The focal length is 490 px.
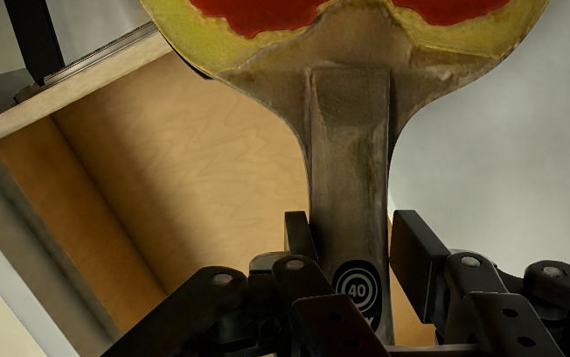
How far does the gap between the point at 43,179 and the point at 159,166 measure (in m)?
0.091

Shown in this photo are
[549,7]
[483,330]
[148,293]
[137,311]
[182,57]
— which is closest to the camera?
[483,330]

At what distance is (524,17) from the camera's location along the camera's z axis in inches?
6.42

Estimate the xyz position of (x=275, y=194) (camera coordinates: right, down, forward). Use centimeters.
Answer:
(-0.8, 1.4, 41.0)

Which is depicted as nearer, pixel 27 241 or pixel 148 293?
pixel 27 241

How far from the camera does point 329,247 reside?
0.153 metres

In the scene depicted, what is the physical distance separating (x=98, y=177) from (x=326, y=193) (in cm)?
29.7

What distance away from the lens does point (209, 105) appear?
0.384 meters

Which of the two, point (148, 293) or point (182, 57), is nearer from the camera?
point (182, 57)

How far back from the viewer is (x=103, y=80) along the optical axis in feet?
0.943

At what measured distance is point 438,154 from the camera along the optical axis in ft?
0.762

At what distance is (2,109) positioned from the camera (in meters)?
0.347

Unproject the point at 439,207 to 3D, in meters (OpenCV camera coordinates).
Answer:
(0.075, 0.014, 0.241)

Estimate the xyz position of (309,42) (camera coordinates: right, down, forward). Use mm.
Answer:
(8, -43, 159)

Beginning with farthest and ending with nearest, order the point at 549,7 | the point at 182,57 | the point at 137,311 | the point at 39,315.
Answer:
the point at 137,311 → the point at 39,315 → the point at 549,7 → the point at 182,57

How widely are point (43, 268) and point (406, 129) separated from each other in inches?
9.58

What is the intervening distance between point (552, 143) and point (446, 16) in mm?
109

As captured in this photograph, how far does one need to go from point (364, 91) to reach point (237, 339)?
0.085 meters

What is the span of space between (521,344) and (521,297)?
0.017 m

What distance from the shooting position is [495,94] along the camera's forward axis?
224mm

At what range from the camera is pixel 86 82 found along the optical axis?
0.287 meters

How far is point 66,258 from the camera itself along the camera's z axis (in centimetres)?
32.5
